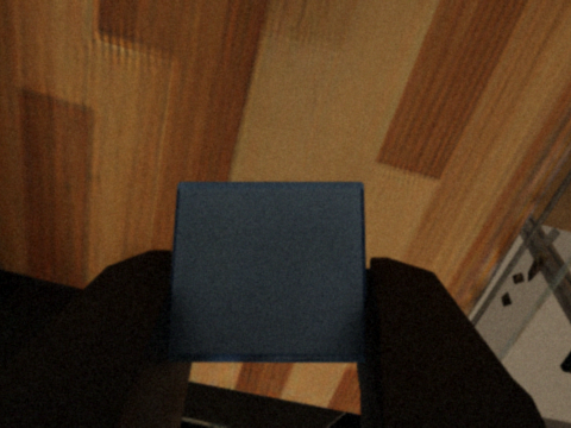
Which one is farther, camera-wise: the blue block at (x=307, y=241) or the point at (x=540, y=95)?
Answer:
the point at (x=540, y=95)
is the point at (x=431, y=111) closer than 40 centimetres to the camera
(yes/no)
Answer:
yes
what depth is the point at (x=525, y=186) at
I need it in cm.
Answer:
roughly 21.1 centimetres
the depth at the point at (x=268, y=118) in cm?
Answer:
roughly 20.3 centimetres
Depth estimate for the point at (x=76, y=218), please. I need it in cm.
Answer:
roughly 23.8 centimetres
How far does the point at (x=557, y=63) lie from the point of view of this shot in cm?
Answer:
roughly 18.1 centimetres
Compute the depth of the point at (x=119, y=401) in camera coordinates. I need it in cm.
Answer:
roughly 5.5 centimetres
